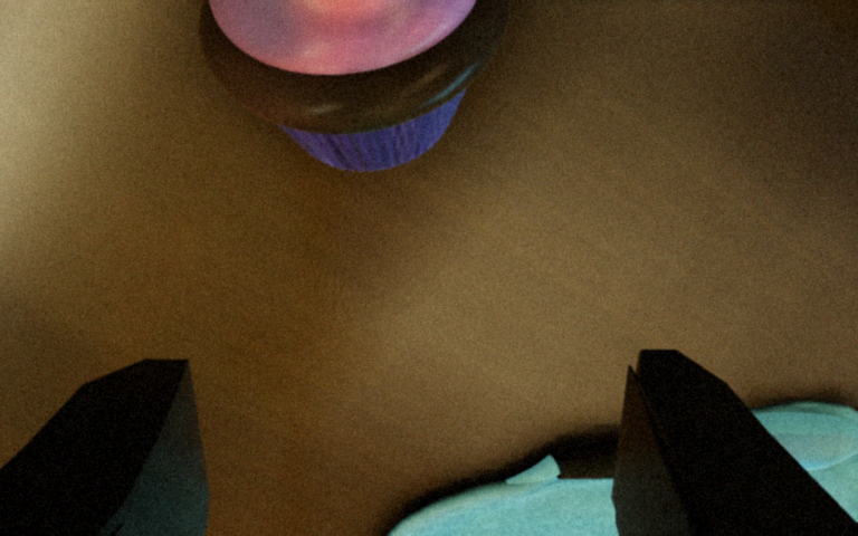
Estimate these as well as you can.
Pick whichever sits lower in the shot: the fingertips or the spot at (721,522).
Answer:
the spot at (721,522)
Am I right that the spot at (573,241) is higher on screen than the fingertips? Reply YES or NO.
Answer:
YES
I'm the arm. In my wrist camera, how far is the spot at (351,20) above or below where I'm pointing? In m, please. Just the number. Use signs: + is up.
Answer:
0.043
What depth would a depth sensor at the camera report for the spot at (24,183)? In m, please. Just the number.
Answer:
0.167
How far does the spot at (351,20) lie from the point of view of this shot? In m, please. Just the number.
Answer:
0.111
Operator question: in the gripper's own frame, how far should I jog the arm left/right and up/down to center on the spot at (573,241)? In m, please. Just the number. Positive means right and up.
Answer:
(0.036, -0.019)
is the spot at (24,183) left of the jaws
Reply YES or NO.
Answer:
YES
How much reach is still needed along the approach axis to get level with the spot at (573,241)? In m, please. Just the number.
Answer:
0.081
